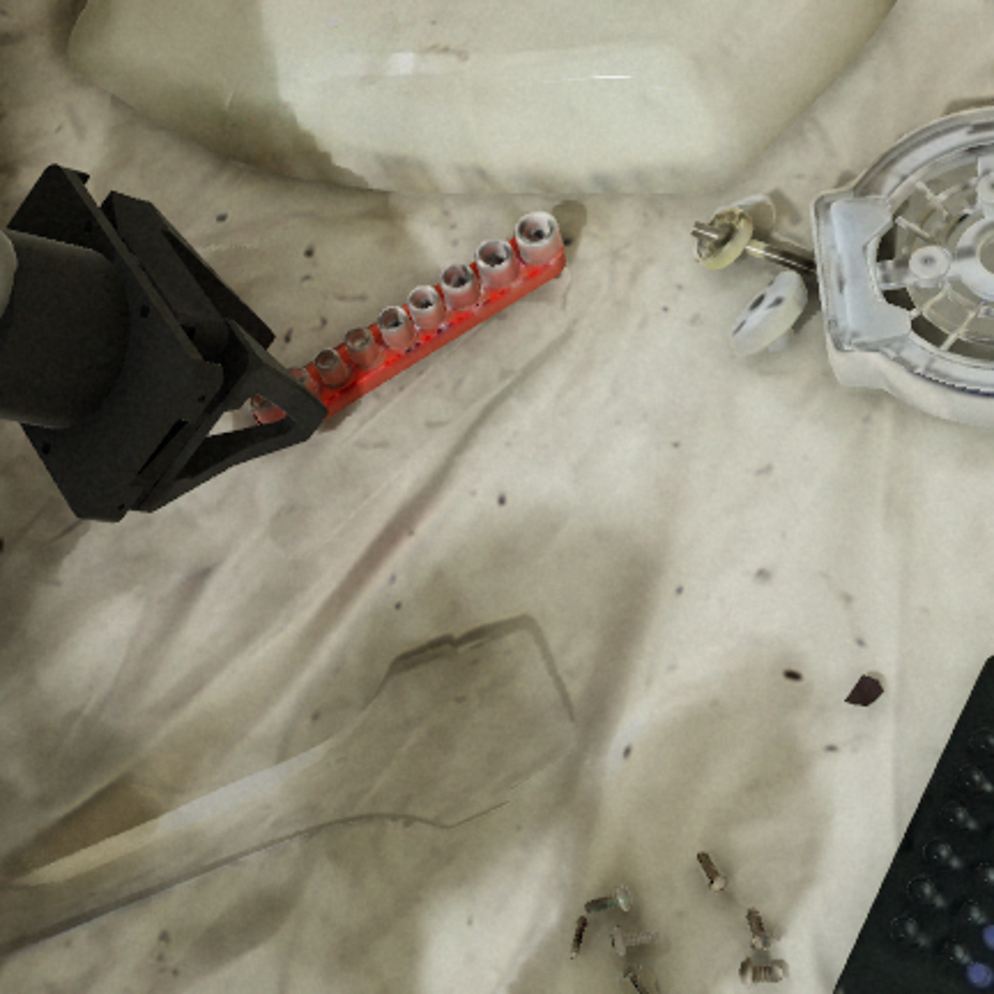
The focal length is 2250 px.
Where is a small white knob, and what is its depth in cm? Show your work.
Position in the image: (788, 297)
Endpoints: (736, 356), (804, 287)
Span in the image = √((804 − 736)² + (356 − 287)²) = 97 px
Physical span ≈ 3.2 cm
Distance = focal length × physical span / span in the image = 2250 × 3.2 / 97 = 74.2 cm
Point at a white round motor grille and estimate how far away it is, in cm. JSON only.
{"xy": [875, 325], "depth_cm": 72.0}
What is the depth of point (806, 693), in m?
0.689
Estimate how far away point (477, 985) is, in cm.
67.1
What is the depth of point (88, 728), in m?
0.742
